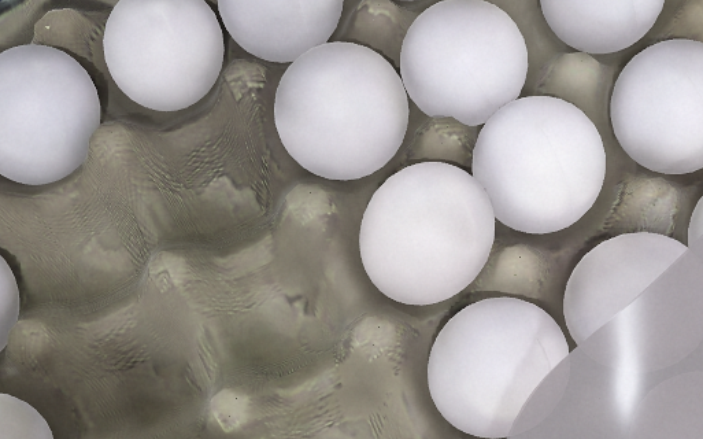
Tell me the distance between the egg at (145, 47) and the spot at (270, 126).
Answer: About 1.9 inches.
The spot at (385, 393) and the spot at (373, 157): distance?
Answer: About 3.0 inches.
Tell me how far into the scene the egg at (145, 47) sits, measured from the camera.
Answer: About 14.1 inches.
